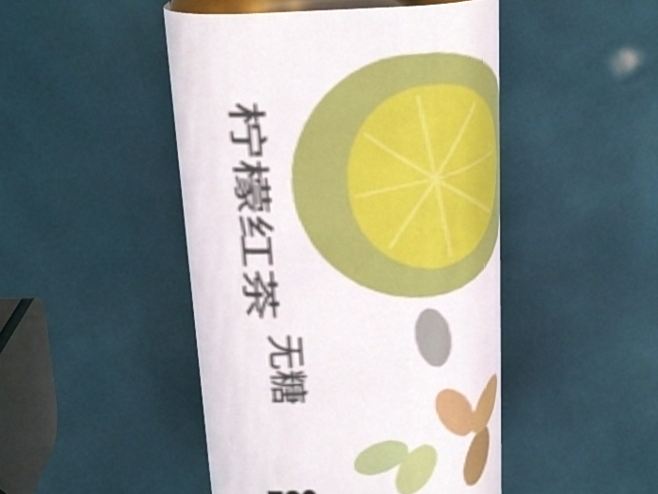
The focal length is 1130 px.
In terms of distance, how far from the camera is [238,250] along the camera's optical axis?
0.201 metres

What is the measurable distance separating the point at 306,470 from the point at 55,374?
86 millimetres

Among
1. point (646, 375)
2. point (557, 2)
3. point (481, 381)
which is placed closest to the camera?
point (481, 381)

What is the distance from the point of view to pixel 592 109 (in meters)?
0.252

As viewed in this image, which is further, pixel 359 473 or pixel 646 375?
pixel 646 375

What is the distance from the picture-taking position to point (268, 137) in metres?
0.193

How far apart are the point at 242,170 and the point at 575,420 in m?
0.126

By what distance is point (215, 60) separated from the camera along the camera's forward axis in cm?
19.0

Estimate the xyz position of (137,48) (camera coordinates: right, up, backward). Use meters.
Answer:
(-0.042, 0.043, -0.248)

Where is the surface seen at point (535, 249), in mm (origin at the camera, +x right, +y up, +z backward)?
(48, -1, -264)

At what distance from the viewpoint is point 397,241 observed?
7.82 inches

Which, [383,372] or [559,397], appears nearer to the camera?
[383,372]

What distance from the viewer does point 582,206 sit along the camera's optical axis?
260 millimetres

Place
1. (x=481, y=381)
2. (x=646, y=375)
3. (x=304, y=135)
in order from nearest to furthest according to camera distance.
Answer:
(x=304, y=135) < (x=481, y=381) < (x=646, y=375)

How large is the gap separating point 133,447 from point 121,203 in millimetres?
63

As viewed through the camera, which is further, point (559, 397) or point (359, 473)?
point (559, 397)

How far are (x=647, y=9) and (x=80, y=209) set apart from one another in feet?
0.441

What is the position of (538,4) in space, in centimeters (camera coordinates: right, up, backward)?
(4.6, 5.3, -24.5)

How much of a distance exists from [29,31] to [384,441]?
0.385 feet

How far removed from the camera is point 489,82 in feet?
0.646

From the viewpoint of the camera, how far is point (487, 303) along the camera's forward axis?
0.209 m

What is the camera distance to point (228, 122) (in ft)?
0.634

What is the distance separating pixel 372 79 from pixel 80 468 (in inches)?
5.62
